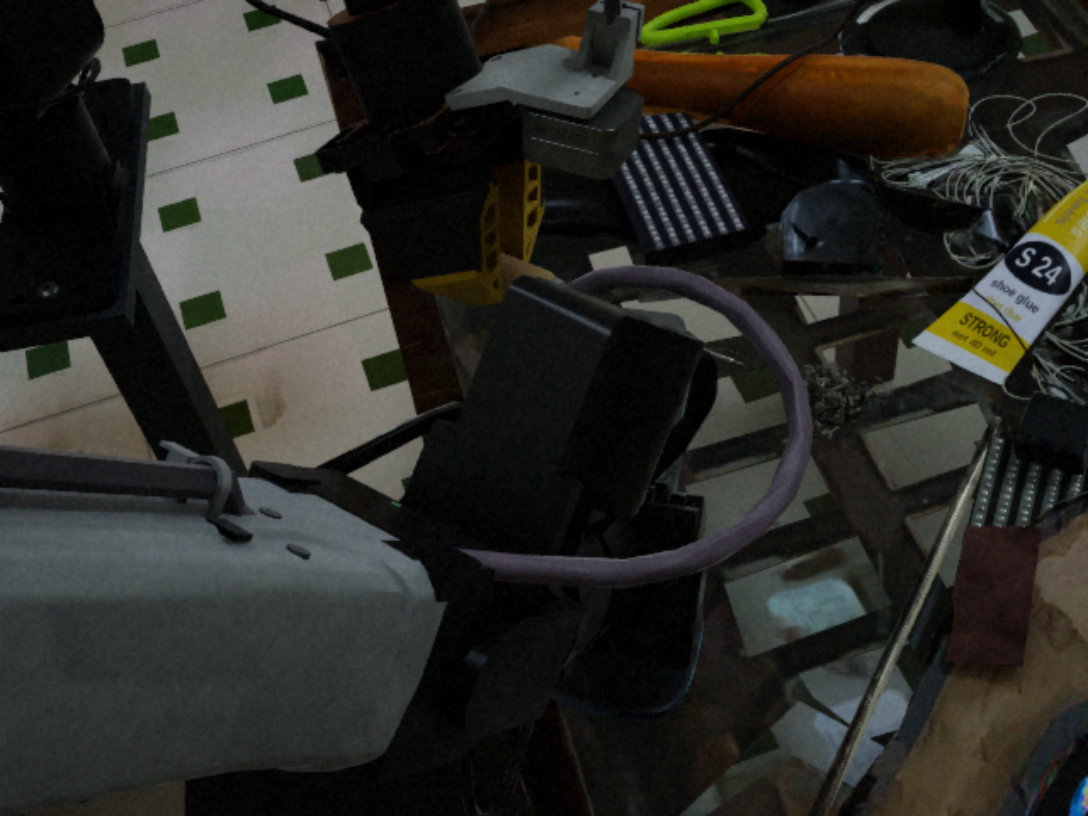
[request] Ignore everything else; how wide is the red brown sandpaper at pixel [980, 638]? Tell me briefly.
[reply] 3.1 centimetres
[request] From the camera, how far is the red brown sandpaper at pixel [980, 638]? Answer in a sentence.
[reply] I'd say 55.4 centimetres.
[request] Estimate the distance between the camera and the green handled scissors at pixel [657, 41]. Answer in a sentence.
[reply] The camera is 84.1 centimetres from the green handled scissors at pixel [657, 41].
